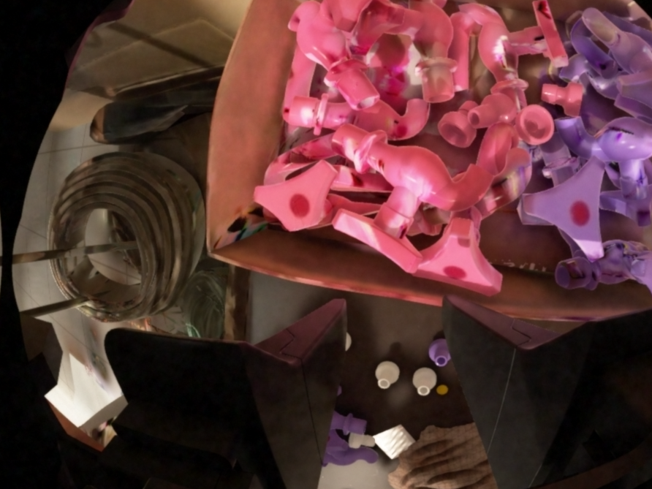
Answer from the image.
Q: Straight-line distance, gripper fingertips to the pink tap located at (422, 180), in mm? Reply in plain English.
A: The Euclidean distance from the gripper fingertips to the pink tap located at (422, 180) is 71 millimetres.
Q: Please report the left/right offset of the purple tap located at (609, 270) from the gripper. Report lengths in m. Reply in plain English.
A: The horizontal offset in the image from the tool tip to the purple tap located at (609, 270) is 0.133 metres right.
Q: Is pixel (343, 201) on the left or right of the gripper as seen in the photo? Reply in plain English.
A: Relative to my fingers, pixel (343, 201) is on my left.
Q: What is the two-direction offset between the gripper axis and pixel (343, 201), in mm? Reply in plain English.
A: The in-plane displacement from the gripper axis to pixel (343, 201) amounts to 25 millimetres left and 28 millimetres up.
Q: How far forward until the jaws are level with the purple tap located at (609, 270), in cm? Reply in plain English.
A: The approach depth from the fingertips to the purple tap located at (609, 270) is about 3.8 centimetres.
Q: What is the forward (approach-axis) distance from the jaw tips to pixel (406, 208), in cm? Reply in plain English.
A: The fingertips would draw level with pixel (406, 208) after a forward move of 5.8 centimetres.
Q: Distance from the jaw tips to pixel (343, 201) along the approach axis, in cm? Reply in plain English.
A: The fingertips would draw level with pixel (343, 201) after a forward move of 9.5 centimetres.
